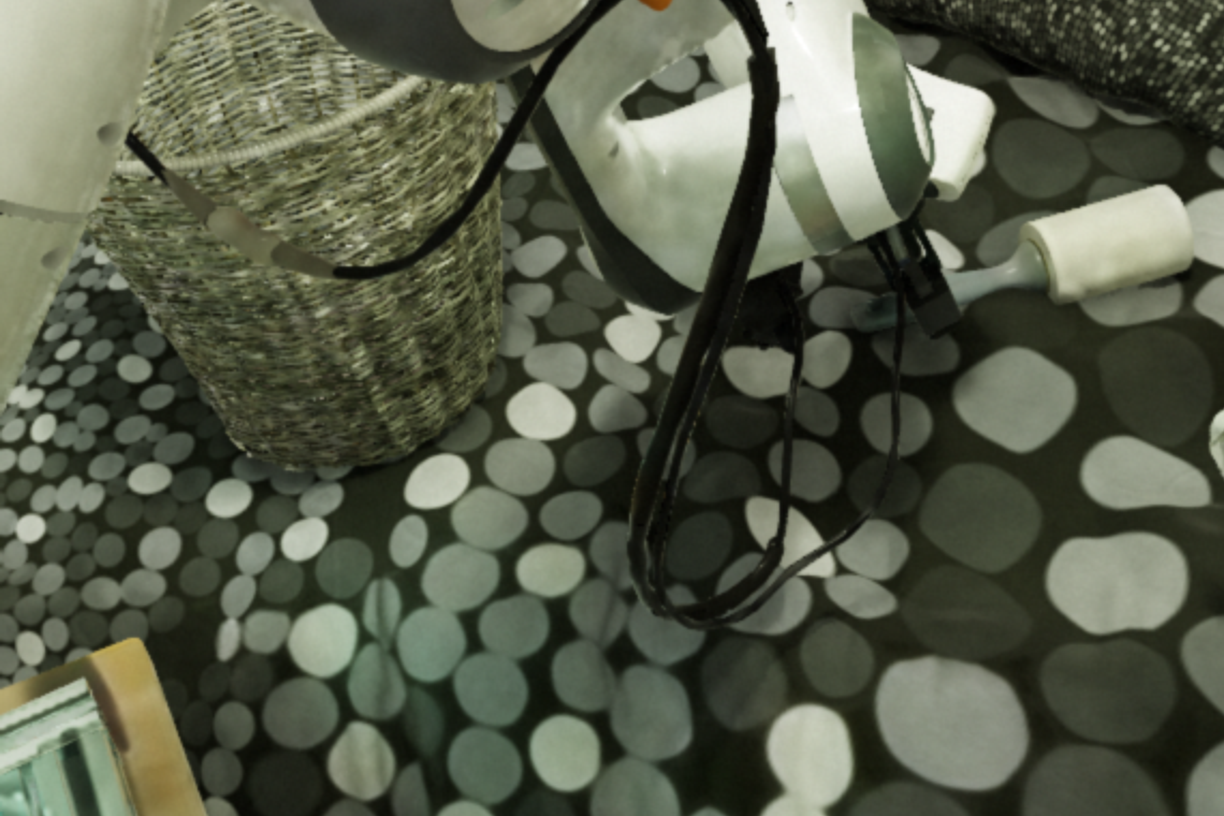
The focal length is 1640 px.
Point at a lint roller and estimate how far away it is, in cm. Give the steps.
Pixel: (1119, 237)
Edge pixels: (1057, 215), (1082, 299)
Size in pixels = √((1082 − 1057)² + (299 − 215)²) = 88 px
Actual size ≈ 5.9 cm
Depth = focal length × actual size ÷ size in pixels = 1640 × 5.9 ÷ 88 = 110.0 cm
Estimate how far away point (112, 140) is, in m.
0.433
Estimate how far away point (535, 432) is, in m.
1.036
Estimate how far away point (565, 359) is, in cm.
107.5
